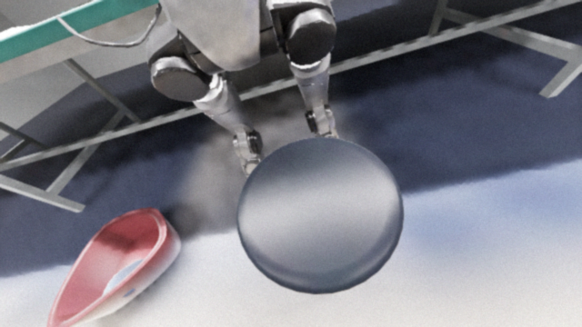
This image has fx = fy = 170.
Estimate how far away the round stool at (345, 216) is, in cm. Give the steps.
Real span ≈ 31.5 cm
Edges: (236, 216), (404, 216)
Span in pixels = 404 − 236 = 168 px
Distance = focal length × real span / span in pixels = 170 × 31.5 / 168 = 31.9 cm
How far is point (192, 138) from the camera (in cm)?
134.1
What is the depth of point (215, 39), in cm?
23.2
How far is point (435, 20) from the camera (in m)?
1.31
